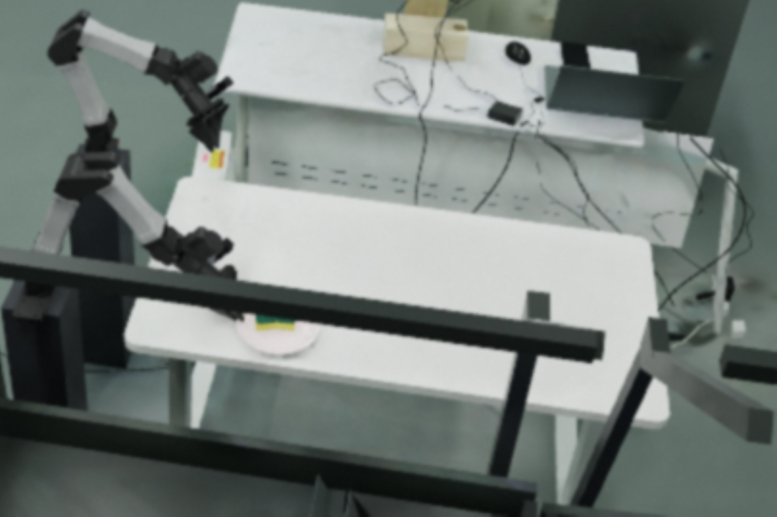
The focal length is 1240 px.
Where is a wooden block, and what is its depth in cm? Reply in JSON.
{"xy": [418, 24], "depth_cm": 367.8}
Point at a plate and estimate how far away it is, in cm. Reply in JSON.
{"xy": [272, 344], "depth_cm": 278.2}
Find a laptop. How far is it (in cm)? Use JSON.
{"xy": [641, 93], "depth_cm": 337.4}
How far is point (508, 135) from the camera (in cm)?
361.8
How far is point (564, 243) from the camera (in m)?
3.101
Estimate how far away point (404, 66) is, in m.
3.661
